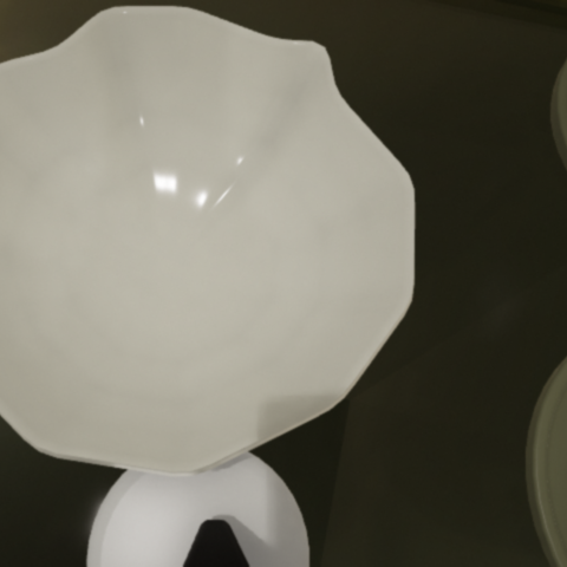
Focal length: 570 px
closer_to_gripper point (319,84) vs point (186,251) = Point (186,251)
gripper move toward the coaster at (549,422) = 7.5 cm to the right / 1.0 cm up / 2.2 cm forward
lateral gap from the fingertips to the white scalloped dish at (165,204) = 1.1 cm to the left
pre-approach fingertip alignment for point (136,418) = 1.4 cm to the left / 2.2 cm up
gripper approach offset of the white scalloped dish at (165,204) = 5.4 cm
lens-to-point (136,418) distance = 10.7 cm
